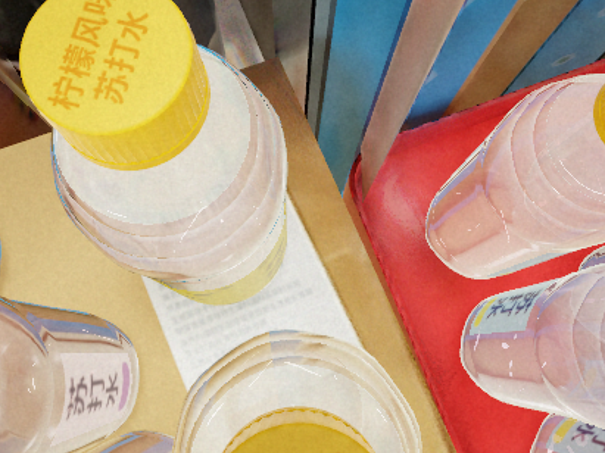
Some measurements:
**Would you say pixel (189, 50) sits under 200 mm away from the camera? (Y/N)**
Y

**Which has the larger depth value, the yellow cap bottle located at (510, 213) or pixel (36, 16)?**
the yellow cap bottle located at (510, 213)

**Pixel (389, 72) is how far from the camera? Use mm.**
252 mm

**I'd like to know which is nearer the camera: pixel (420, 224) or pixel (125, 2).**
pixel (125, 2)

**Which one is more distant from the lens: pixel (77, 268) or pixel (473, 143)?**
pixel (473, 143)

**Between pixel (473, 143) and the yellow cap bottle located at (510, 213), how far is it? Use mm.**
152 mm

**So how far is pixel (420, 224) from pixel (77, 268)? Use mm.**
192 mm

